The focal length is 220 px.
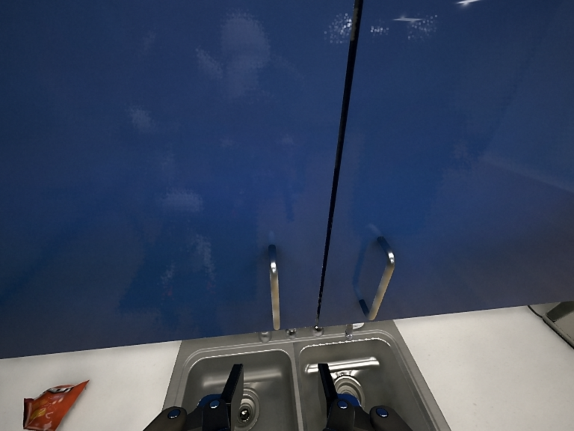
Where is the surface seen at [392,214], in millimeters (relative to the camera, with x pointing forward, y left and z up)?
(205, -96, 1)

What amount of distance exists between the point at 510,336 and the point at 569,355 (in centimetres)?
16.7

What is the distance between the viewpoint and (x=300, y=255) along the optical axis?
0.731 feet

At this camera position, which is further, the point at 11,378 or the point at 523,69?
the point at 11,378

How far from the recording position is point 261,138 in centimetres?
15.4

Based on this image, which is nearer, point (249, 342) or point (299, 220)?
point (299, 220)

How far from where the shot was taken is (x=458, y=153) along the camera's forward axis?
0.578 ft

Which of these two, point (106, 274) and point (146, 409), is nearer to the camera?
point (106, 274)

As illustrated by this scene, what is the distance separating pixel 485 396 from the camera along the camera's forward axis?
70.0 cm

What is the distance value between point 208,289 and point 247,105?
0.186 meters

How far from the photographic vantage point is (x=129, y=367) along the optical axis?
0.770 m

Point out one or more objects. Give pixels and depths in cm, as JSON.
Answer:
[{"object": "orange snack bag", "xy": [48, 404], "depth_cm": 63.8}]

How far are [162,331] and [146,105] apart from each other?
0.846 feet

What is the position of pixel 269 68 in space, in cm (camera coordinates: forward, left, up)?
(13.2, 1.0, 8.7)

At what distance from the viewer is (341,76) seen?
0.138m

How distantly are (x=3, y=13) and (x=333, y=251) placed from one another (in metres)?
0.256

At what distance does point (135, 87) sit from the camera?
131 millimetres

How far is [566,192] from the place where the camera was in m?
0.212
